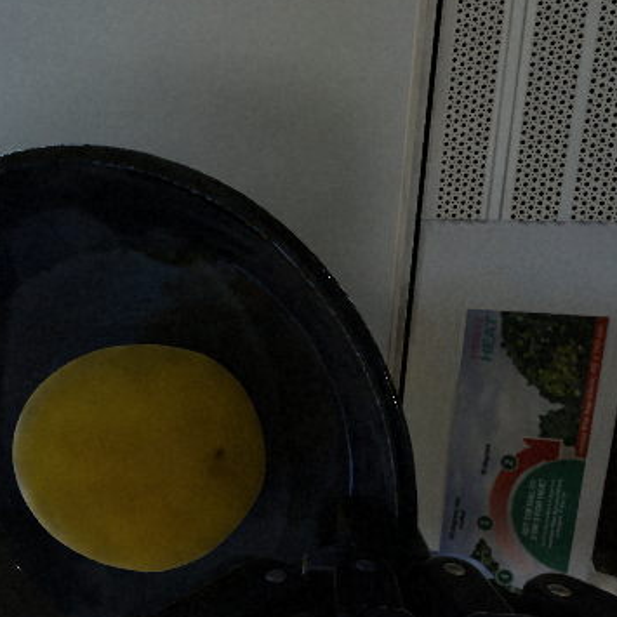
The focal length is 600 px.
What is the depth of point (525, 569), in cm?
38.1
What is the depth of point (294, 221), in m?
0.230
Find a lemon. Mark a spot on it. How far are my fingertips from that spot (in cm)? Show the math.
Where the fingertips would meet: at (369, 528), depth ≈ 16.8 cm
Lemon: at (169, 487), depth ≈ 15.3 cm
Ahead = object depth - fingertip depth = 15.3 - 16.8 = -1.5 cm
Right of the fingertips ≈ -5.4 cm
Down from the fingertips ≈ -1.4 cm
Total distance = sqrt(ahead^2 + right^2 + down^2) = sqrt((-1.5)^2 + (-5.4)^2 + (-1.4)^2) = 5.8 cm
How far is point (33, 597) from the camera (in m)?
0.229
